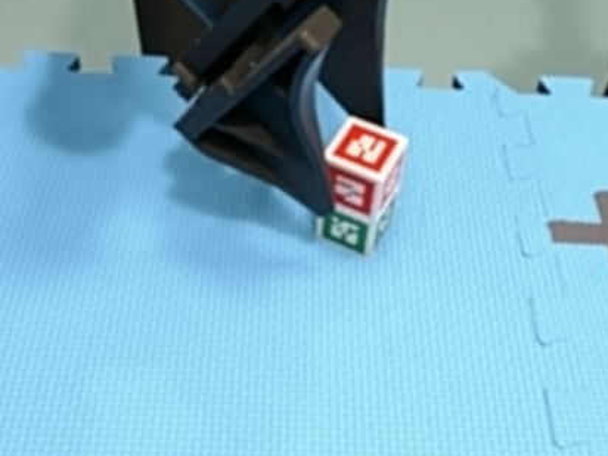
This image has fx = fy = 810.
How far apart, point to point, are the red cube located at <366, 183> and the spot at <266, 356>?
a: 15 centimetres
b: 7 centimetres
c: 5 centimetres
d: 10 centimetres
d
Checking: how far is the green cube located at <351, 235> from my camera right now?
a: 44 centimetres
b: 76 centimetres
a
What is the direct line distance between the green cube located at <351, 235> and the spot at <503, 233>?
a: 9 centimetres
b: 18 centimetres
c: 5 centimetres
a
Find the depth of the spot at <244, 450>.
a: 17 centimetres
b: 37 centimetres
c: 8 centimetres
b
The red cube located at <366, 183> is how far from the camera?
a: 40 centimetres
b: 59 centimetres
c: 86 centimetres
d: 126 centimetres
a
The spot at <244, 450> from the spot at <207, 251>, distance?
a: 5 centimetres
b: 8 centimetres
c: 12 centimetres
c
Distance between the spot at <589, 446> and the spot at <291, 164> please
a: 20 centimetres
b: 9 centimetres
c: 88 centimetres
d: 42 centimetres
a
I'd like the distance from the camera to the spot at <503, 233>.
a: 46 centimetres
b: 25 centimetres
a
